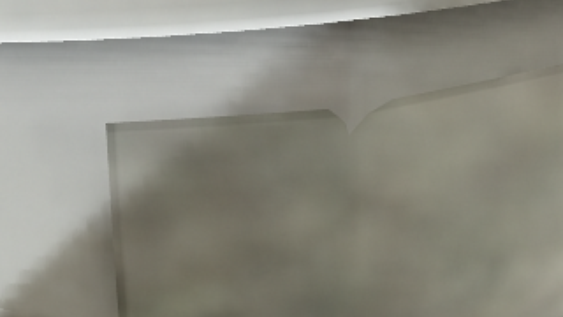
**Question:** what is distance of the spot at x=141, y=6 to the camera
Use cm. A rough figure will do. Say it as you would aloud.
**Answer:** three centimetres

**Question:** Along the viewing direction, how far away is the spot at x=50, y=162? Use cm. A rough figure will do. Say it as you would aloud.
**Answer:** three centimetres

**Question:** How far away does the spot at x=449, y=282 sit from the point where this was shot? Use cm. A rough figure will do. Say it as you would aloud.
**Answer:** four centimetres

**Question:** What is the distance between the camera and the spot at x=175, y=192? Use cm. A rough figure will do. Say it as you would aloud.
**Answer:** three centimetres

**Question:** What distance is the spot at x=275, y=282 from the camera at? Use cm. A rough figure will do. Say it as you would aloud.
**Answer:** four centimetres

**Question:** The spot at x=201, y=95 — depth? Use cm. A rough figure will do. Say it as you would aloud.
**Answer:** three centimetres

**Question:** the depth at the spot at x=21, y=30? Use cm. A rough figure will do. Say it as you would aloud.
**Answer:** three centimetres

